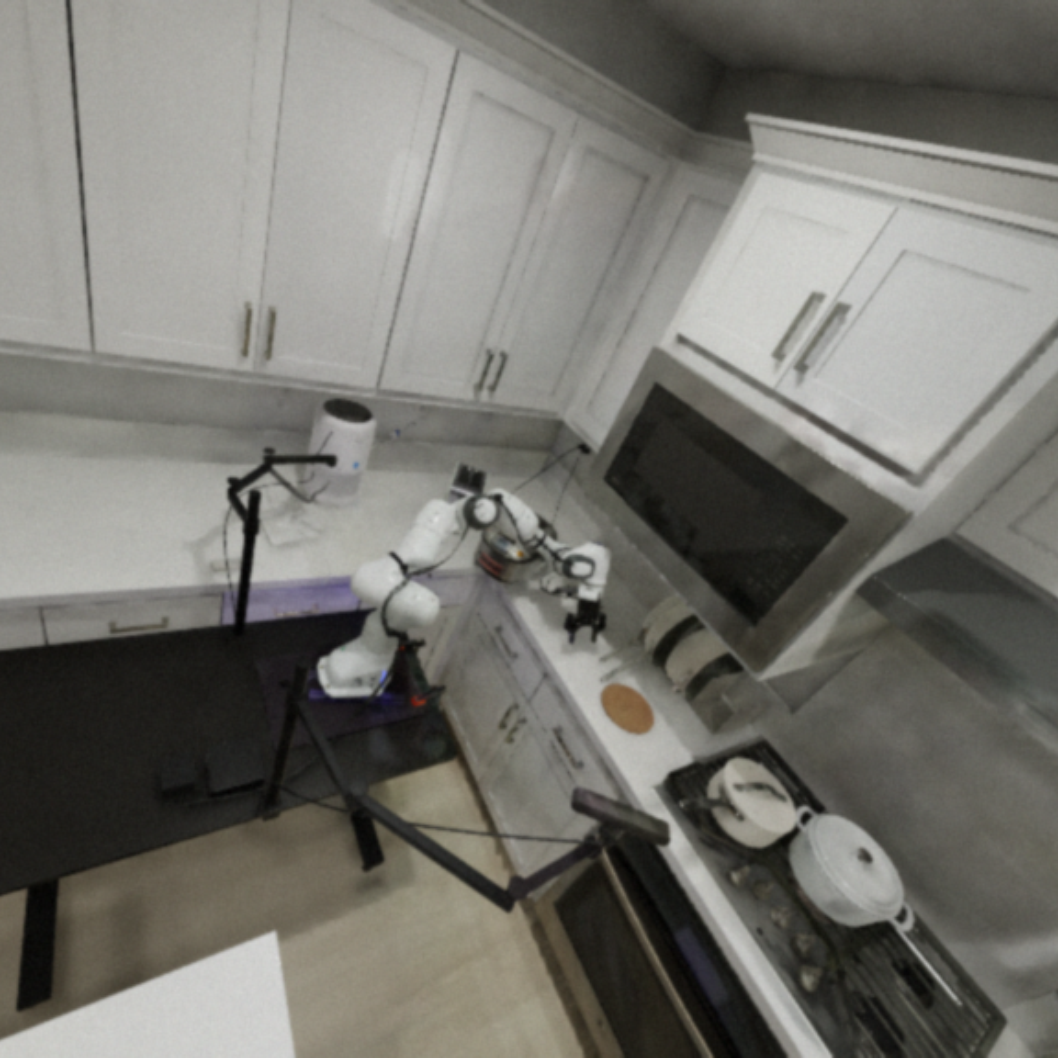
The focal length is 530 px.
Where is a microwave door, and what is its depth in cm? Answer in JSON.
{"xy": [678, 454], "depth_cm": 141.6}
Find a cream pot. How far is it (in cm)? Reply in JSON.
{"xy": [741, 825], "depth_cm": 138.1}
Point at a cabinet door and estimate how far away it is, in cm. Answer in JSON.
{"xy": [502, 180], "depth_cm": 153.2}
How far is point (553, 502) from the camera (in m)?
2.71
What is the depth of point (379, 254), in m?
1.52
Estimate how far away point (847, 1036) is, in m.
1.19
